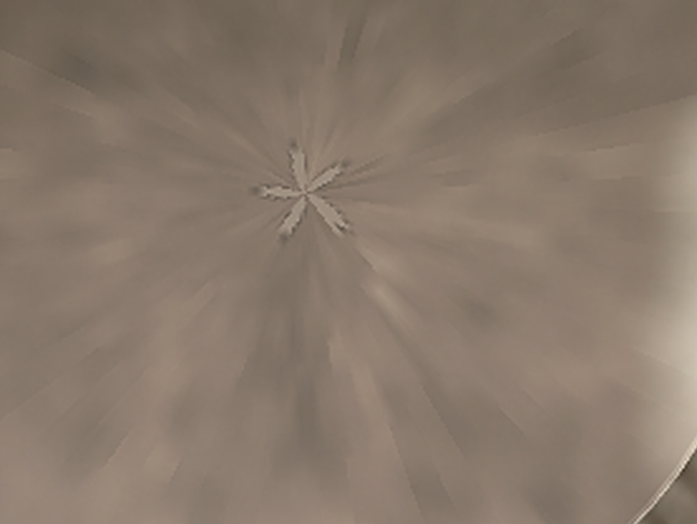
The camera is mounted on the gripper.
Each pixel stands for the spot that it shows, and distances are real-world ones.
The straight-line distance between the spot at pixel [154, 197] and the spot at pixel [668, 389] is 3 centimetres.
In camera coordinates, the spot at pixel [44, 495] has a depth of 12 centimetres.
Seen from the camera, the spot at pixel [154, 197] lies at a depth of 12 centimetres.
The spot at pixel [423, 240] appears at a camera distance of 12 centimetres.
